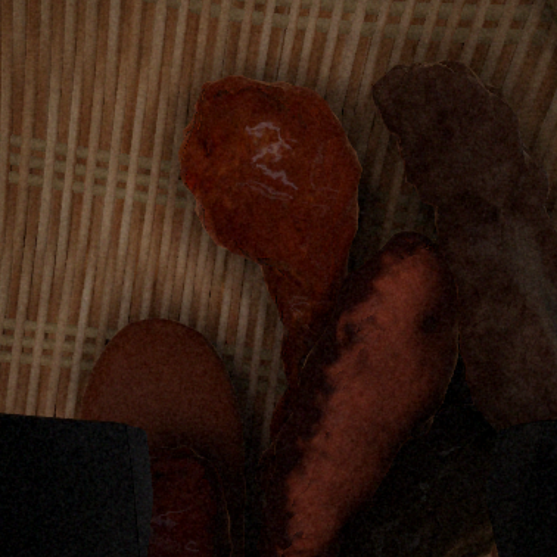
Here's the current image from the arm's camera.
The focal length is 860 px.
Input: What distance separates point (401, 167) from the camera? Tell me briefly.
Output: Around 169 mm.
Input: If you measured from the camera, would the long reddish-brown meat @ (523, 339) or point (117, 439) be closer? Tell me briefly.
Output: Point (117, 439) is nearer the lens.
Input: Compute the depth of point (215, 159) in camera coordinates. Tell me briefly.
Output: About 154 mm.
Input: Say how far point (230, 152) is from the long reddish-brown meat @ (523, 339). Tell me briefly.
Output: Best guess: 59 mm.
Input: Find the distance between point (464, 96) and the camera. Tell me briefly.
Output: It's 139 mm away.
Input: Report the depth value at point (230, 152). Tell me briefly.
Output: 151 mm or so.
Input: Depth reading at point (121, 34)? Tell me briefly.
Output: That's 160 mm.
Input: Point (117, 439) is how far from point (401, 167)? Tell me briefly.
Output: About 103 mm apart.
